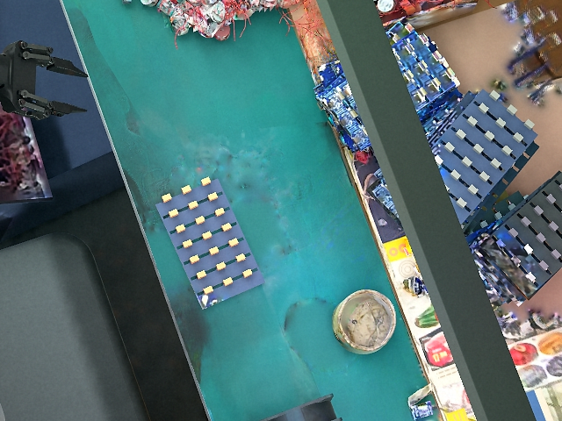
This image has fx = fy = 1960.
The depth at the blue board panel at 209,240 is 9.0 feet.
The round container at 354,318 is at a depth of 9.0 feet.
Measured in 3D, the distance from the blue board panel at 209,240 to the round container at 354,318 is 0.8 feet.
